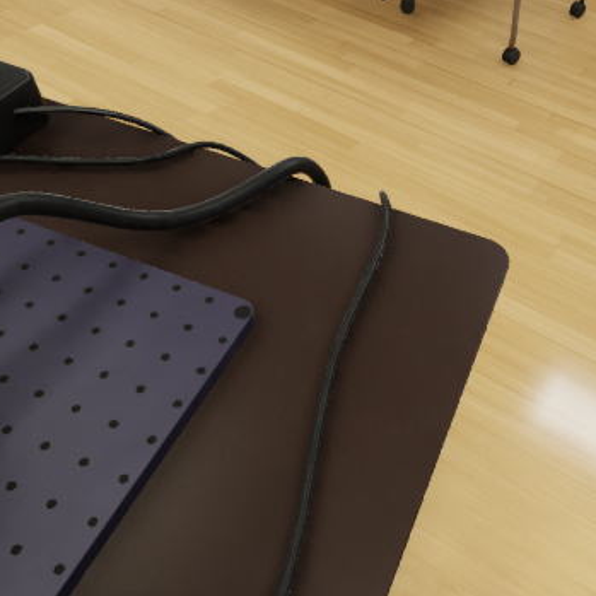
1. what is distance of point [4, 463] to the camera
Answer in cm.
37.0 centimeters or so.
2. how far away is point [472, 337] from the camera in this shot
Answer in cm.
Around 41.6 centimeters.
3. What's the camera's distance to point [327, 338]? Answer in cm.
About 42.4 centimeters from the camera.
